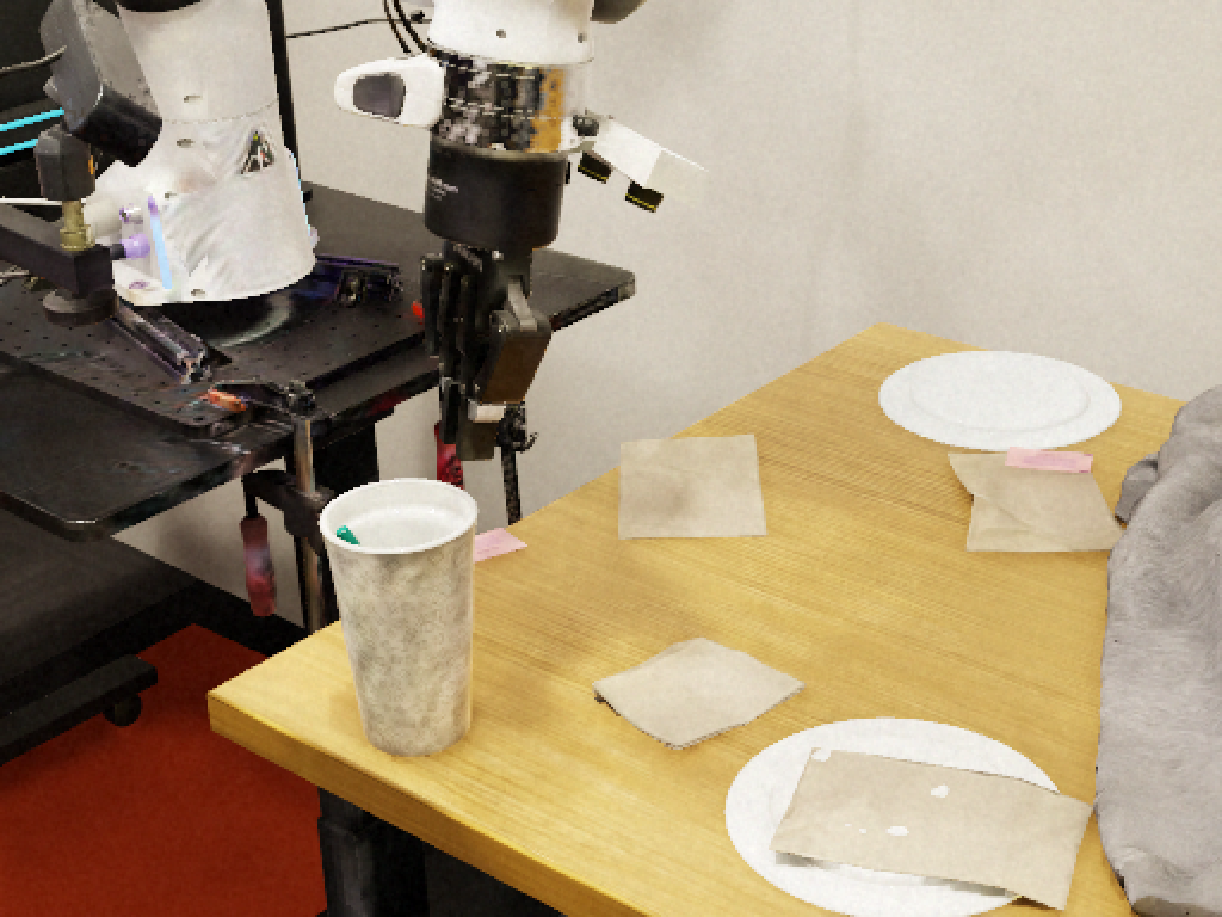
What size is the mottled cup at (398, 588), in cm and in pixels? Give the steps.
Actual size ~ 16.2 cm
Edges: (398, 480), (398, 757)
Size in pixels = 757 - 480 = 277 px
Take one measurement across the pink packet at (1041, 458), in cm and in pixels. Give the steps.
Actual size ~ 6.0 cm
Edges: (1007, 456), (1090, 463)
Size in pixels = sqrt((1090 - 1007)**2 + (463 - 456)**2) = 83 px
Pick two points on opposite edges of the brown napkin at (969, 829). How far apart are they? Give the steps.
Actual size ~ 15.8 cm
Edges: (792, 792), (1078, 852)
Size in pixels = sqrt((1078 - 792)**2 + (852 - 792)**2) = 292 px
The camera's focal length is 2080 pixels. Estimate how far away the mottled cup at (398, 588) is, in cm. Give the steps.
Depth = focal length * actual size / size in pixels = 2080 * 16.2 / 277 = 121.6 cm
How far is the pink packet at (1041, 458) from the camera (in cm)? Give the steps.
Depth = focal length * actual size / size in pixels = 2080 * 6.0 / 83 = 150.4 cm
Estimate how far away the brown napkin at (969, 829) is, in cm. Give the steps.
Depth = focal length * actual size / size in pixels = 2080 * 15.8 / 292 = 112.5 cm
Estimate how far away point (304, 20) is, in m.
2.435
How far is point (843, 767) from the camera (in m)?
1.183
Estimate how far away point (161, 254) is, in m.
1.627
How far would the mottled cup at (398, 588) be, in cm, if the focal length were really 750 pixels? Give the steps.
Depth = focal length * actual size / size in pixels = 750 * 16.2 / 277 = 43.9 cm
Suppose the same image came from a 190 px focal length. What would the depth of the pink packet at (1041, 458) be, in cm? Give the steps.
Depth = focal length * actual size / size in pixels = 190 * 6.0 / 83 = 13.7 cm
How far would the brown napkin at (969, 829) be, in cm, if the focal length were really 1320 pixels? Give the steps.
Depth = focal length * actual size / size in pixels = 1320 * 15.8 / 292 = 71.4 cm
